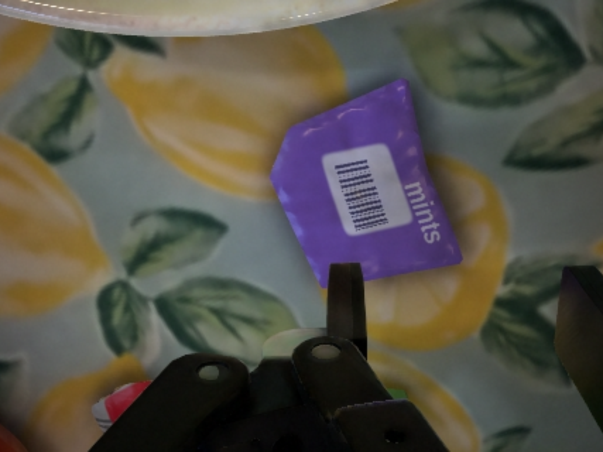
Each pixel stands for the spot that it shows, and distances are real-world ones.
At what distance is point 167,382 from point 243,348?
171mm

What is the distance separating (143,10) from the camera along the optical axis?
0.581 ft

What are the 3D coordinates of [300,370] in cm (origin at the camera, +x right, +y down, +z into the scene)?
(0.0, 2.3, 12.0)

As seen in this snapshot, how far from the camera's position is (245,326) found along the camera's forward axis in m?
0.284

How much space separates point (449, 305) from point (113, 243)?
0.125 metres

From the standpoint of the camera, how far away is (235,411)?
119 mm

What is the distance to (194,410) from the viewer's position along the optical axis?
0.362ft

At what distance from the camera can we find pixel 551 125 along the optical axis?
258 mm

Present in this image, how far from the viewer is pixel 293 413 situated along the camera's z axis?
12.1 cm

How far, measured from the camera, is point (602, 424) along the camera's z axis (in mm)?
143

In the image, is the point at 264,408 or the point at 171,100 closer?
the point at 264,408

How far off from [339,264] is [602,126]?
140mm

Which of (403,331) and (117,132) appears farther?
(403,331)

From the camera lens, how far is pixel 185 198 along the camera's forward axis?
0.880 ft

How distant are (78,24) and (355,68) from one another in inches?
4.02

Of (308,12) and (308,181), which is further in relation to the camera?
(308,181)

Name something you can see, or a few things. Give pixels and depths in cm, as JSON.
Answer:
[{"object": "small purple packet", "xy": [372, 205], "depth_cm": 26.0}]

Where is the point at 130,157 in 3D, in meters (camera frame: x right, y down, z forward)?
(-0.059, -0.024, 0.264)
